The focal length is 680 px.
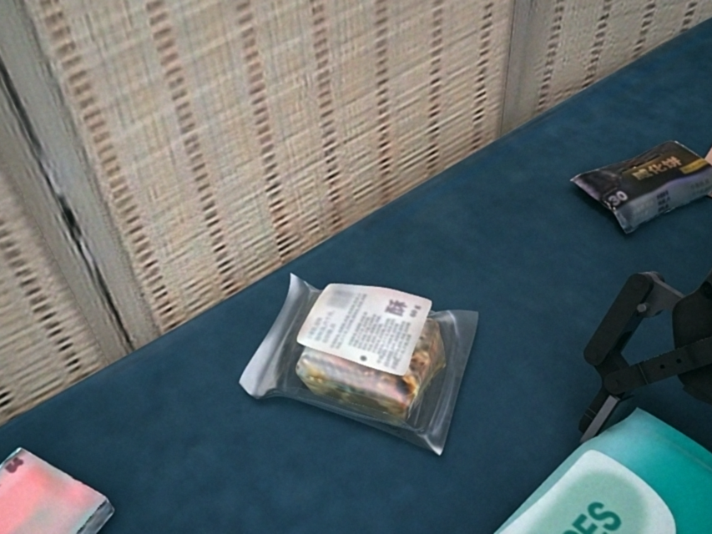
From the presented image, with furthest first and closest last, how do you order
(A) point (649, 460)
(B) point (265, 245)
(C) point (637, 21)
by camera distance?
(C) point (637, 21)
(B) point (265, 245)
(A) point (649, 460)

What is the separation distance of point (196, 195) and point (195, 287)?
119 mm

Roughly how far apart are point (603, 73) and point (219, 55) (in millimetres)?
502

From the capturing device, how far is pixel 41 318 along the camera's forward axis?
0.632 meters

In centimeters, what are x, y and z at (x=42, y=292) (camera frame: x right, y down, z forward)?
(-28.7, 2.3, 61.8)

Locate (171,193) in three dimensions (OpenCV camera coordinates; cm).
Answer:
(-17.5, -6.9, 64.2)

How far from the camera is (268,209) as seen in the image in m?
0.718

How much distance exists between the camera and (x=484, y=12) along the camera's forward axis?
70.1cm

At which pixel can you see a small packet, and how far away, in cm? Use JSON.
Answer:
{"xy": [631, 188], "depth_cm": 55.9}

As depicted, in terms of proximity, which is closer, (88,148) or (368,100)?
(88,148)

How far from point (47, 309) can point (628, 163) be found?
54.1cm

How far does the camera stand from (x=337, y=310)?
45.6 cm

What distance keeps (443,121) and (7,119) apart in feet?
1.472

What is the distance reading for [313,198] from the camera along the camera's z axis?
0.742m

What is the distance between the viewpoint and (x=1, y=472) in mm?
415

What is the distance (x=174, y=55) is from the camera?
1.833 ft

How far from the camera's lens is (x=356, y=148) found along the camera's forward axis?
0.728 metres

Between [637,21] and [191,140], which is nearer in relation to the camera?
[191,140]
